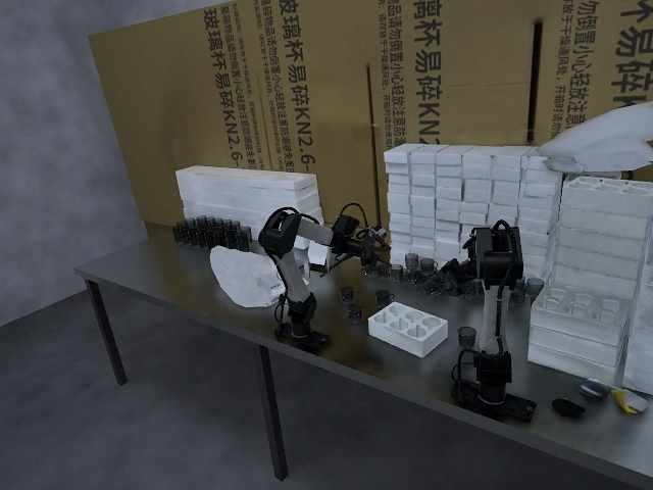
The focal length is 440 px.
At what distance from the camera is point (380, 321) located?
1.469 metres

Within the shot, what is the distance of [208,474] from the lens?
1891mm

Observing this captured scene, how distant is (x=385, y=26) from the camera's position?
170.3 centimetres

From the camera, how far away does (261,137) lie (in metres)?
2.299

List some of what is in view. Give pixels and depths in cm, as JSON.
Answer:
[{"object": "brown carton", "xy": [155, 115], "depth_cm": 274.6}]

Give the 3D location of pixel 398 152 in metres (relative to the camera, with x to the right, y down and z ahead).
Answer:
(0.273, -0.351, 1.675)

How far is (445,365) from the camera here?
127.2cm

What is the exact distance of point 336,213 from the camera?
220.7cm

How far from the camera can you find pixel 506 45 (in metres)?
1.491

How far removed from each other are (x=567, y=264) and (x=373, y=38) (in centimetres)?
111.9

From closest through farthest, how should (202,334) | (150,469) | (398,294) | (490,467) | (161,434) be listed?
(398,294), (490,467), (150,469), (161,434), (202,334)

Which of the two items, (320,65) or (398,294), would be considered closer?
(398,294)

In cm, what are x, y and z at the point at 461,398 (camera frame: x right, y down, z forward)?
(34.3, 39.0, 111.8)

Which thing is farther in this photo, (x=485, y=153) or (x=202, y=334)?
(x=202, y=334)

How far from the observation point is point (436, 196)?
1.661m

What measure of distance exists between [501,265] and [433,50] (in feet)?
3.347

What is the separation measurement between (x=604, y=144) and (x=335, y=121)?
1.083 m

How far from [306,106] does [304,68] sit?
0.165 m
